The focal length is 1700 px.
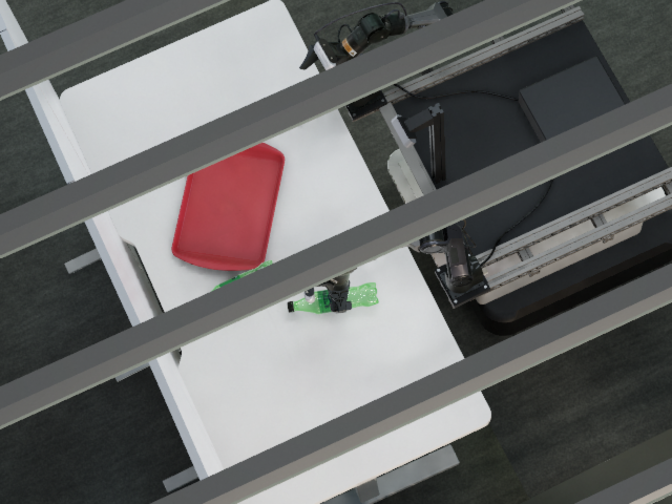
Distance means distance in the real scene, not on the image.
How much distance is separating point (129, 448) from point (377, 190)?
4.001ft

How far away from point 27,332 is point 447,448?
1.384m

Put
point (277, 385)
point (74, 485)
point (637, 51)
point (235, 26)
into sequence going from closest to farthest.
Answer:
point (277, 385) → point (235, 26) → point (74, 485) → point (637, 51)

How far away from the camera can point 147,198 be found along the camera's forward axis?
15.425ft

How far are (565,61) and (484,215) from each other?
20.22 inches

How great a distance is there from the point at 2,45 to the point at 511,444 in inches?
86.21

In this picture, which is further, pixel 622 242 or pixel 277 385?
pixel 622 242

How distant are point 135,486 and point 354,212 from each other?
46.81 inches

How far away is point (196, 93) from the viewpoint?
15.764 ft

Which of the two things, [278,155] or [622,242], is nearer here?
[278,155]

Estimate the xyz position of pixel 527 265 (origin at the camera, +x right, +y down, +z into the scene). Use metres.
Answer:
(0.507, 0.035, 4.495)

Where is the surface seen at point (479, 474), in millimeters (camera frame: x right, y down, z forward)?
(432, 670, 5123)

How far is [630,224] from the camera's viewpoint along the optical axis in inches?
177.64

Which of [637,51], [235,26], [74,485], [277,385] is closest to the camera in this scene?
[277,385]

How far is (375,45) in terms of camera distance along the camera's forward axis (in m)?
5.658

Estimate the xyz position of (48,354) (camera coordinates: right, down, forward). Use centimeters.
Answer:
(-90.6, 32.3, 535.8)

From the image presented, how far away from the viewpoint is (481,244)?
178.98 inches

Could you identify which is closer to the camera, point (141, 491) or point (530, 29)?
point (530, 29)

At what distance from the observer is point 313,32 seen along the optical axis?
5.693 meters

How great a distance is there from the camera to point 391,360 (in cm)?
448.6

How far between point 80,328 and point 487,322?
4.236ft

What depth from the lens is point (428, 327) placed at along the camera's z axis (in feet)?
14.801

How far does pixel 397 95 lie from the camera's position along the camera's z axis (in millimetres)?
4693
